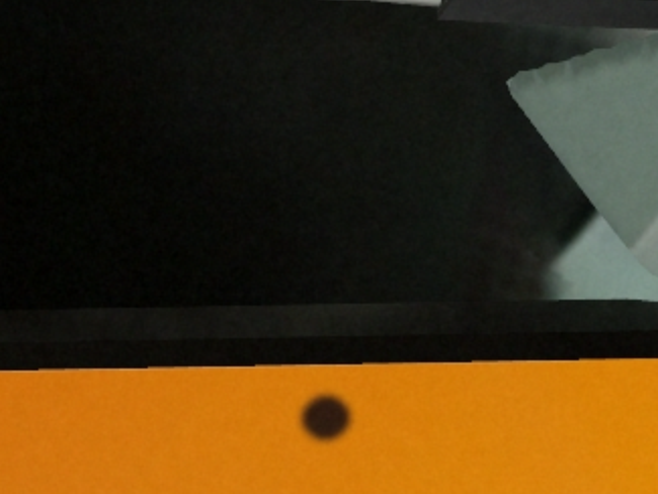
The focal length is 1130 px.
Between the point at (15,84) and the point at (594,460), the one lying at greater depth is the point at (15,84).
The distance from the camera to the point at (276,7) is 0.15 m.
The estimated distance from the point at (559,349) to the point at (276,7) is 0.07 m.
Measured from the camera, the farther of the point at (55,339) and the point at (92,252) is the point at (92,252).
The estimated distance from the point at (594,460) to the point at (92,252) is 0.08 m.
